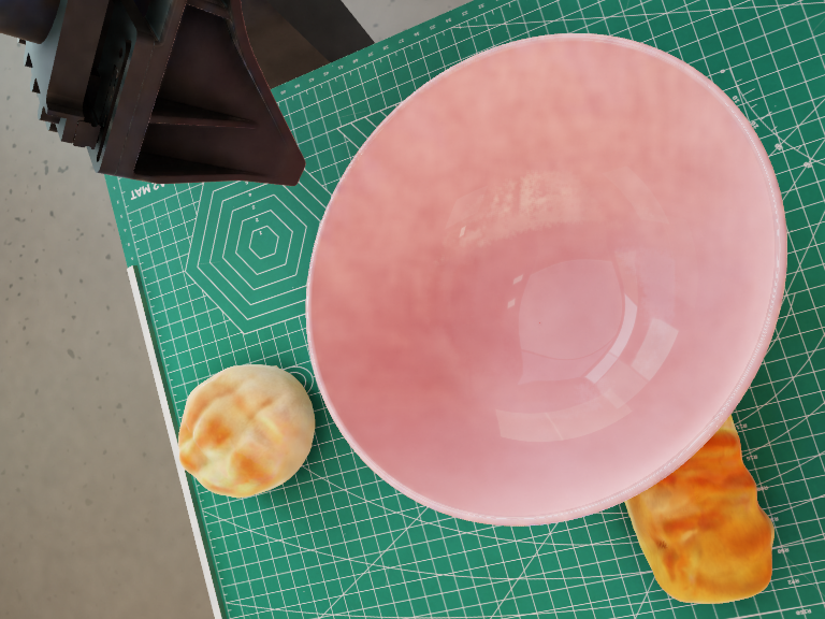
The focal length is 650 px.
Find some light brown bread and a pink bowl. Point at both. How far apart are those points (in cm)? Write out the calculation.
Light brown bread: at (254, 417), depth ≈ 36.2 cm
Pink bowl: at (476, 298), depth ≈ 36.1 cm
Difference in the image plane ≈ 13.9 cm
Depth difference = 36.2 − 36.1 = 0.1 cm
Distance = √(difference in the image plane² + depth difference²) = √(13.9² + 0.1²) = 13.9 cm
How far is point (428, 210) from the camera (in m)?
0.351
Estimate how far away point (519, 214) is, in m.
0.354
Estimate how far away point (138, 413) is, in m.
1.290
